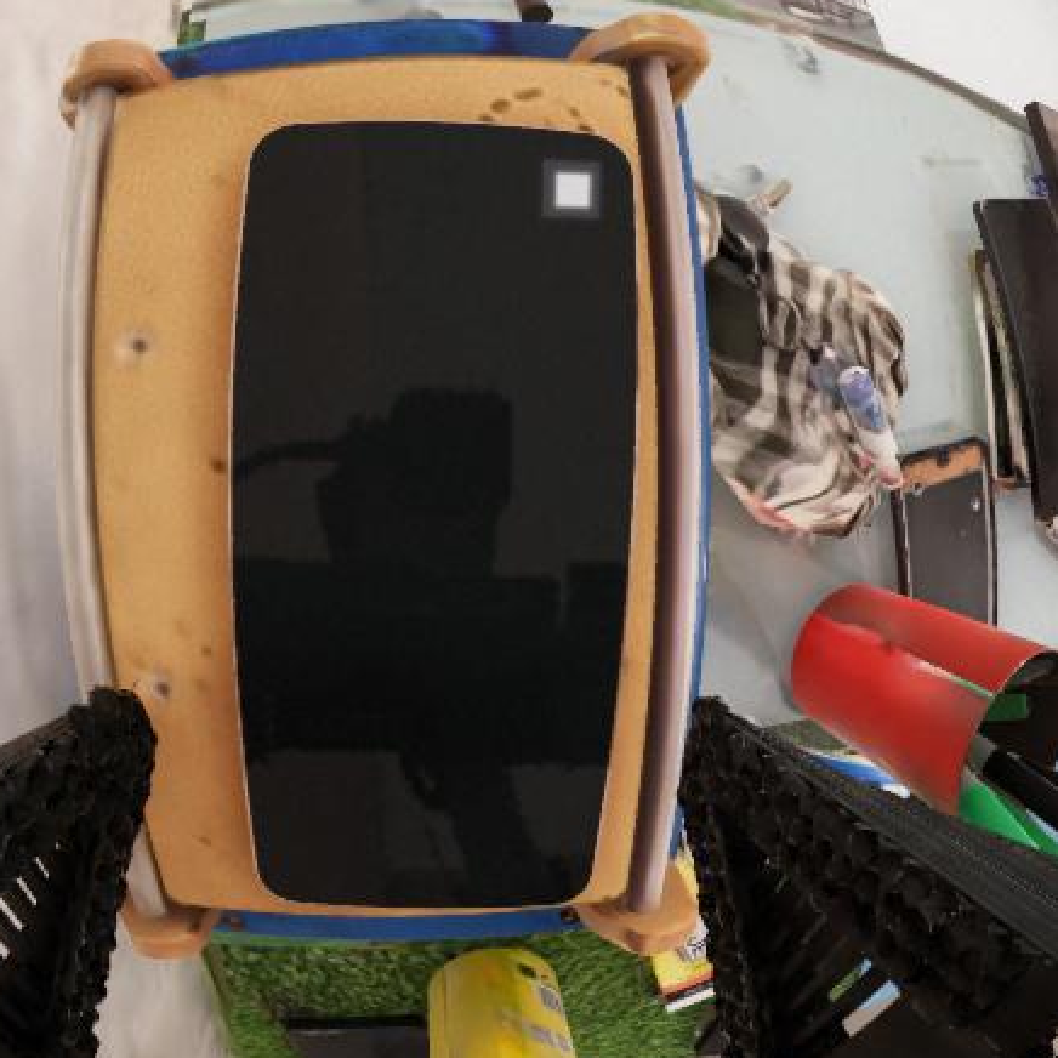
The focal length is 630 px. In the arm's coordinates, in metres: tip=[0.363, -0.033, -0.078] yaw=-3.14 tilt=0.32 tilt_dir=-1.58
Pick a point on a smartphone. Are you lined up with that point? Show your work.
Smartphone: pixel (404, 656)
Going straight down, the gripper lands at: (414, 699)
Offset right in the picture ≈ -0.002 m
Offset up in the picture ≈ 0.008 m
Picture right, in the arm's axes = (cos(yaw), sin(yaw)) = (cos(-3.14), sin(-3.14)) = (-1.000, -0.002)
Picture up, in the arm's axes = (-sin(yaw), cos(yaw)) = (0.002, -1.000)
Move = offset right × picture right + offset up × picture up = -0.002 × (-1.000, -0.002) + 0.008 × (0.002, -1.000) = (0.002, -0.008) m
Goal = tip + move = (0.363, -0.033) + (0.002, -0.008) = (0.365, -0.041) m
Distance to move = √(0.002² + (-0.008)²) = 0.008 m
Lined up (within 0.02 m)? 0.008 < 0.02, so yes
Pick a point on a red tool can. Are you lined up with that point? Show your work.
Red tool can: pixel (920, 653)
Going straight down, the gripper lands at: (414, 699)
Offset right in the picture ≈ 0.170 m
Offset up in the picture ≈ -0.012 m (as if seen from straight overhead; perspective puts the point's pixel above the landing spot)
Picture right, in the arm's axes = (cos(yaw), sin(yaw)) = (cos(-3.14), sin(-3.14)) = (-1.000, -0.002)
Picture up, in the arm's axes = (-sin(yaw), cos(yaw)) = (0.002, -1.000)
Move = offset right × picture right + offset up × picture up = 0.170 × (-1.000, -0.002) + (-0.012) × (0.002, -1.000) = (-0.170, 0.012) m
Goal = tip + move = (0.363, -0.033) + (-0.170, 0.012) = (0.193, -0.021) m
Distance to move = √((-0.170)² + 0.012²) = 0.170 m
Lined up (within 0.02 m)? 0.170 ≥ 0.02, so no
